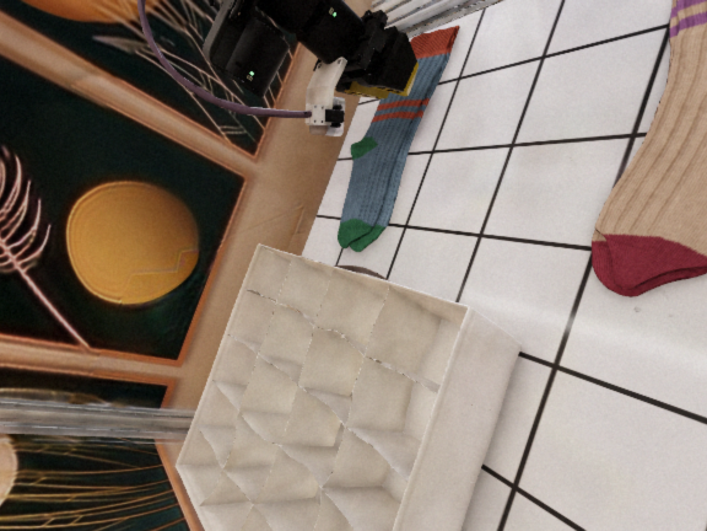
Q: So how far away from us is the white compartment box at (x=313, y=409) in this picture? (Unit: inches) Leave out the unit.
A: 15.9
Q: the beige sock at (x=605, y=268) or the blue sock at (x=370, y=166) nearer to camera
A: beige sock
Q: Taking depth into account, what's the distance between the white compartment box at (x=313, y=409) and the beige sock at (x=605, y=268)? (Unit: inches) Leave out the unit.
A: 11.7
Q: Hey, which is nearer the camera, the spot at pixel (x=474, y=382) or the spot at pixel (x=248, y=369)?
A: spot at pixel (x=474, y=382)
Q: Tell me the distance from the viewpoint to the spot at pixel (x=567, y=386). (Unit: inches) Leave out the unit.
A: 12.1
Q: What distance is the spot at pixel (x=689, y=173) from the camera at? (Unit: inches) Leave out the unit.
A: 11.5
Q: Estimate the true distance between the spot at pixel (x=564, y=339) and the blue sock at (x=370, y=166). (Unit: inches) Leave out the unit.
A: 13.0
